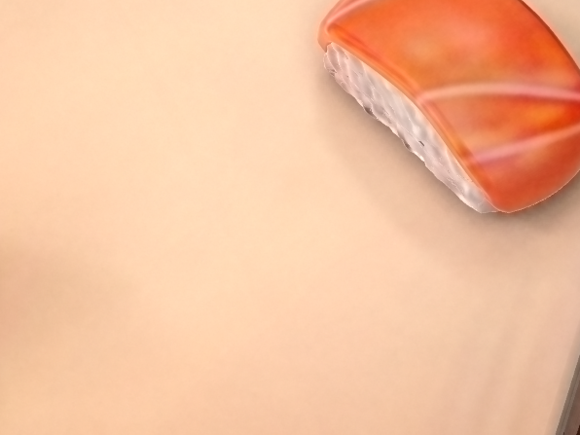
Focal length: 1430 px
Q: is point 399,23 further away than 0.41 metres from cam
1) No
2) Yes
A: 1) No
Q: Find the distance between point 360,232 and the camera.
1) 0.18 metres
2) 0.27 metres
A: 2) 0.27 metres
Q: Tell me the distance between the camera and point 409,210.
1) 0.27 metres
2) 0.56 metres
3) 0.13 metres
A: 1) 0.27 metres
Q: distance from camera to point 379,28?
1) 0.12 metres
2) 0.26 metres
A: 2) 0.26 metres
Q: please estimate depth for point 558,228
1) 0.41 metres
2) 0.11 metres
3) 0.26 metres
4) 0.17 metres
A: 3) 0.26 metres
Q: the depth at point 343,365?
1) 0.25 metres
2) 0.55 metres
3) 0.12 metres
A: 1) 0.25 metres
Q: What's the range from the camera to point 417,164?
1) 0.28 metres
2) 0.48 metres
A: 1) 0.28 metres
